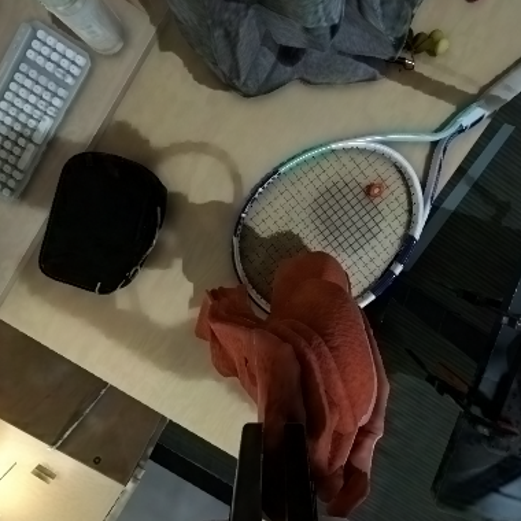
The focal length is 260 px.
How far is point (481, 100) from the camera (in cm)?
42.1
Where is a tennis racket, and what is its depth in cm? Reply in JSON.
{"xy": [517, 80], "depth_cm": 41.5}
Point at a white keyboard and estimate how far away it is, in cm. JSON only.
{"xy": [28, 76], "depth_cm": 42.3}
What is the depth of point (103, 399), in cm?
69.5
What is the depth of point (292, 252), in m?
0.47
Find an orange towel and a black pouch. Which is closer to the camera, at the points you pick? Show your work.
Orange towel: pixel (311, 320), depth ~ 14.6 cm
Black pouch: pixel (99, 241), depth ~ 40.6 cm
Depths: 14.6 < 40.6
Answer: orange towel
